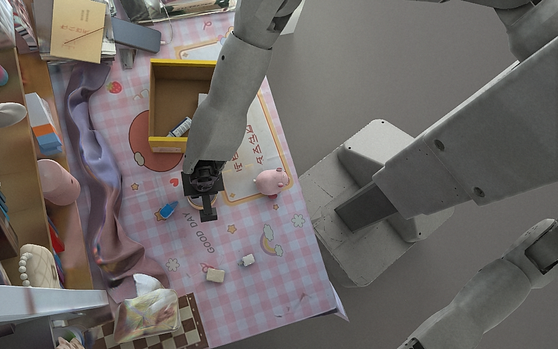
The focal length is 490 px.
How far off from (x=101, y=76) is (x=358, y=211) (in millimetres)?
965

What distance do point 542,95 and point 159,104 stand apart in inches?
41.50

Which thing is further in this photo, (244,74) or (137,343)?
(137,343)

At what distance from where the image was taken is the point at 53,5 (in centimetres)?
138.8

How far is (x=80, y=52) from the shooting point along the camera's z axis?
1374 millimetres

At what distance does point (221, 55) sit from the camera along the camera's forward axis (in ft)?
3.293

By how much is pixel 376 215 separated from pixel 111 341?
35.55 inches

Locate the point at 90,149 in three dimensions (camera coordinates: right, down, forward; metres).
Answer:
(-0.510, -0.067, 1.336)

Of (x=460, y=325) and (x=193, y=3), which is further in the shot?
(x=193, y=3)

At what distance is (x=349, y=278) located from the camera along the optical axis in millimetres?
1920

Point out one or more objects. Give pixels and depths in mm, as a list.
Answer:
- tan exercise book [75,25]: 1386 mm
- little quilted handbag [47,272]: 928 mm
- tissue pack [158,299]: 1201 mm
- blue-grey phone [150,40]: 1479 mm

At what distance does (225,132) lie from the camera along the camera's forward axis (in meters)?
1.057

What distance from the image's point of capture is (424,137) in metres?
1.004

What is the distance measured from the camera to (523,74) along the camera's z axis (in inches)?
27.67

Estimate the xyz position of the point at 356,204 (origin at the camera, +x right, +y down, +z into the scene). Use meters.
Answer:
(0.274, 0.105, 1.741)

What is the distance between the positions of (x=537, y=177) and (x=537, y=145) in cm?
7.0

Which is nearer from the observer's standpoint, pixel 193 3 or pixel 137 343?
pixel 137 343

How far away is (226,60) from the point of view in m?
0.992
